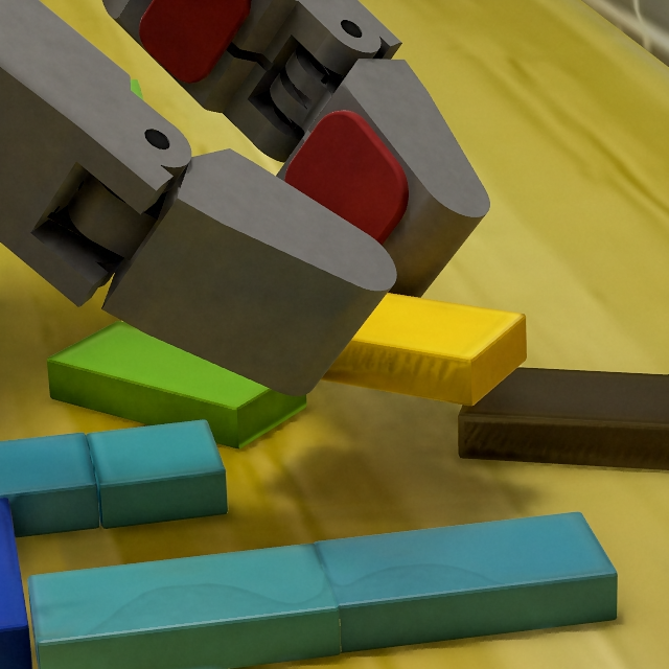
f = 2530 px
- the point at (441, 313) → the light blue block near (453, 577) length: 7.3 cm
- the point at (441, 313) depth: 56.1 cm
- farther-by the point at (131, 411) vs the light blue block near (453, 577): 10.1 cm
